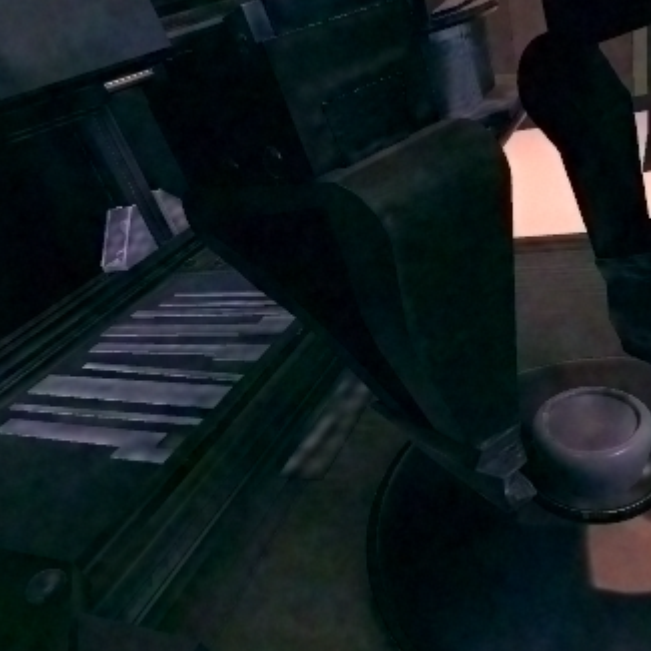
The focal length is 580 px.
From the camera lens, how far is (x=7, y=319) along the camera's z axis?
37.5 cm

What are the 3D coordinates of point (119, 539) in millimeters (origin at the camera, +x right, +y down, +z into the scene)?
(-54, 59, 163)

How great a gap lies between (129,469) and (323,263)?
155mm

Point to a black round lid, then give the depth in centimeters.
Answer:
(561, 623), 9.9 centimeters

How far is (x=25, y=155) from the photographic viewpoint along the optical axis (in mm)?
377

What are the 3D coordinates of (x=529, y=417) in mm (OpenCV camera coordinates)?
(56, 26, 149)

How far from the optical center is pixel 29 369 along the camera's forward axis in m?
0.315

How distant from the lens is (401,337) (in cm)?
6.9

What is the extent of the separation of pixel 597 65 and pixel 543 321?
10.0 cm

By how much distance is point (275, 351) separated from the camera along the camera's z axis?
221 millimetres

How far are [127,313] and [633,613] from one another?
321 mm

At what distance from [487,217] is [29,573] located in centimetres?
13.8

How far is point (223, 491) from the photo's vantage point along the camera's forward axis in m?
0.182

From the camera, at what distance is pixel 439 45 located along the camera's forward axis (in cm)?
40.3

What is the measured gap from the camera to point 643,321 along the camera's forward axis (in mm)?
130

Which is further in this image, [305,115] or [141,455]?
[141,455]

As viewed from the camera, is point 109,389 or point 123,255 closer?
point 109,389
